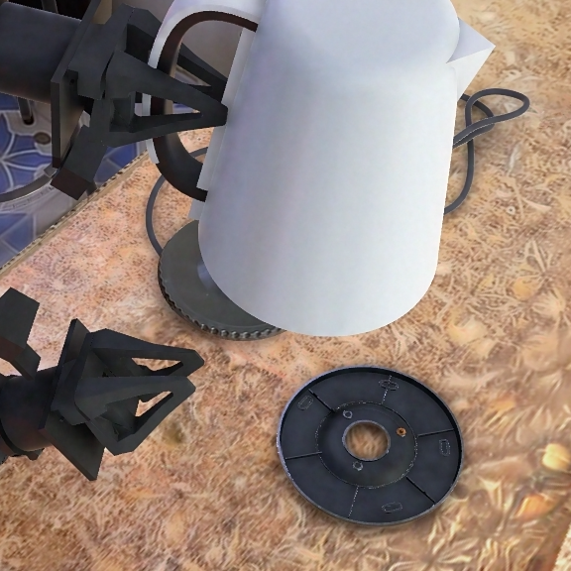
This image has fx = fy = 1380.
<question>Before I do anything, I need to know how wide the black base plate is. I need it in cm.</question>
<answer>16.4</answer>
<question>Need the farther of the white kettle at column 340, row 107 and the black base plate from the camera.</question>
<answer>black base plate</answer>
